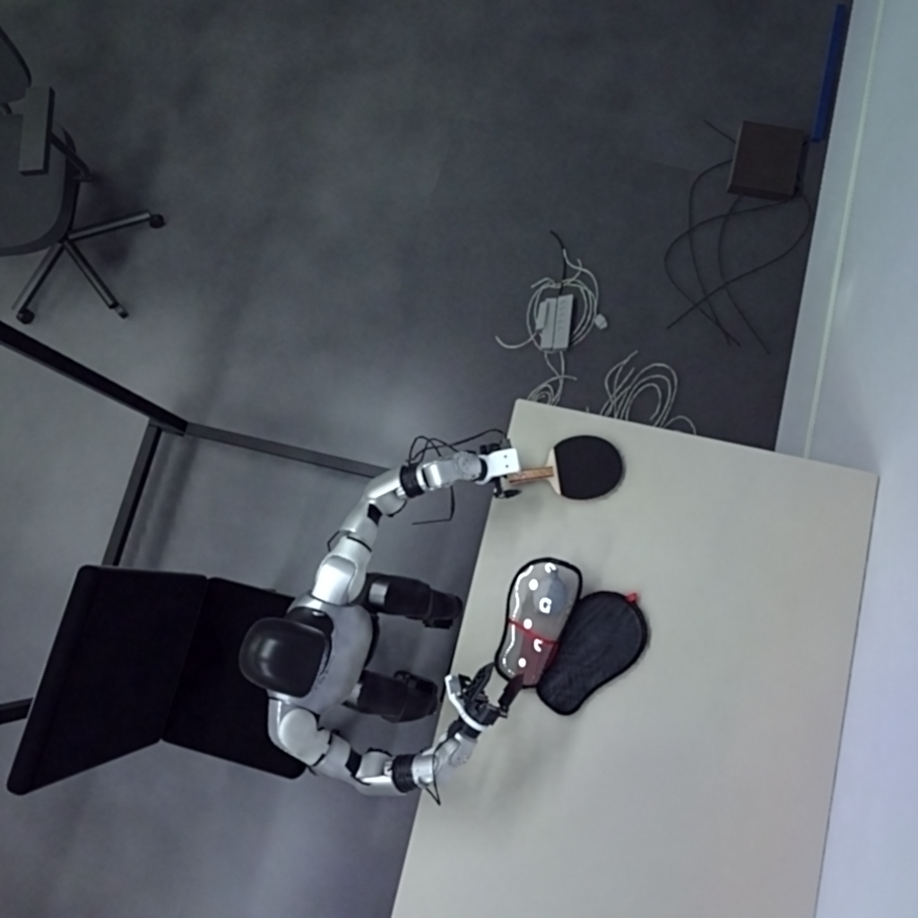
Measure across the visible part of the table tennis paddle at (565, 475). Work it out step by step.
Actual size ≈ 13.4 cm
Edges: (565, 438), (565, 498)
Apparent size = 498 − 438 = 60 px
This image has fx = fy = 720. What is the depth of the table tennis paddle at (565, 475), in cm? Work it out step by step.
Depth = focal length × actual size / apparent size = 720 × 13.4 / 60 = 160.8 cm
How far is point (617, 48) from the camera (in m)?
2.678
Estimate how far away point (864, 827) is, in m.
1.305
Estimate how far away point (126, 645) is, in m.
1.571
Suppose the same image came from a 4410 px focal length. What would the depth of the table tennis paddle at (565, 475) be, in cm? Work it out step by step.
Depth = focal length × actual size / apparent size = 4410 × 13.4 / 60 = 984.9 cm
